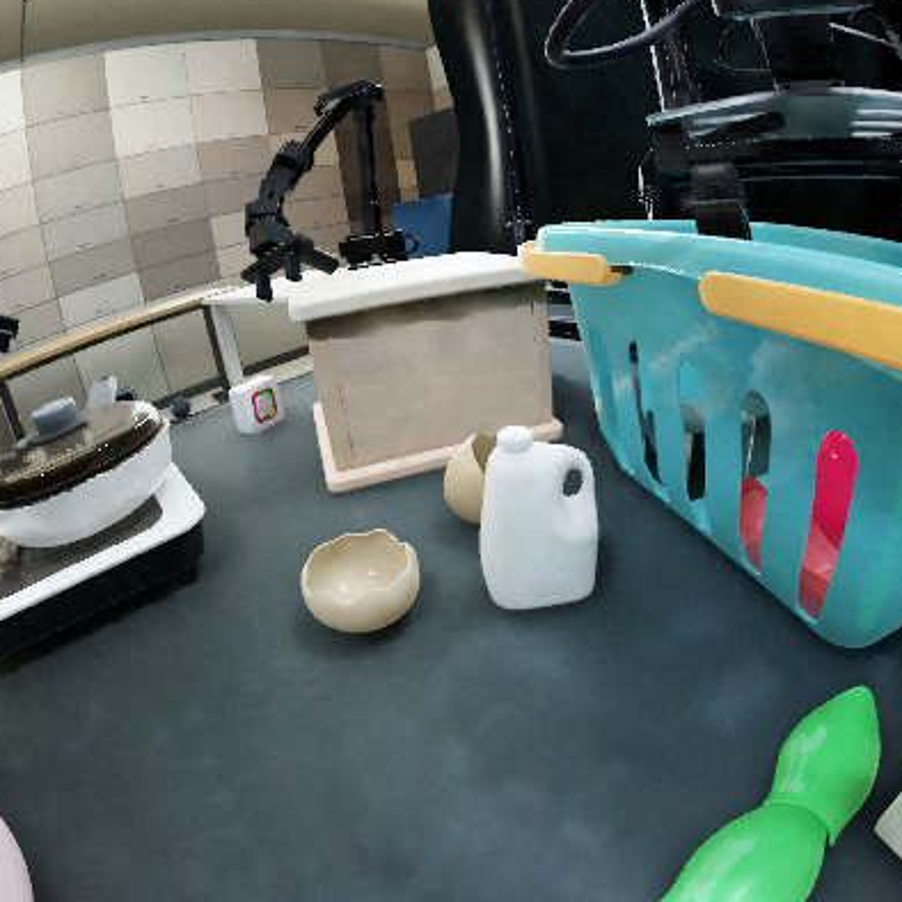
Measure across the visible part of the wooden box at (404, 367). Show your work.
Real span ≈ 13.5 cm
Edge pixels: (318, 387), (549, 336)
Span in pixels = √((549 - 318)² + (387 - 336)²) = 237 px
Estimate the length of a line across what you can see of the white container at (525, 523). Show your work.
Real span ≈ 4.2 cm
Edge pixels: (481, 517), (596, 517)
Span in pixels = 596 - 481 = 115 px
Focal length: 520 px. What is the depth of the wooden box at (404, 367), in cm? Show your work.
Depth = focal length · real span / span in pixels = 520 · 13.5 / 237 = 29.6 cm
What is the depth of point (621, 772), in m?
0.12
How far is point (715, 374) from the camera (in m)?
0.15
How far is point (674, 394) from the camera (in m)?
0.18
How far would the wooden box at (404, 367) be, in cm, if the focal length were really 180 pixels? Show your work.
Depth = focal length · real span / span in pixels = 180 · 13.5 / 237 = 10.3 cm
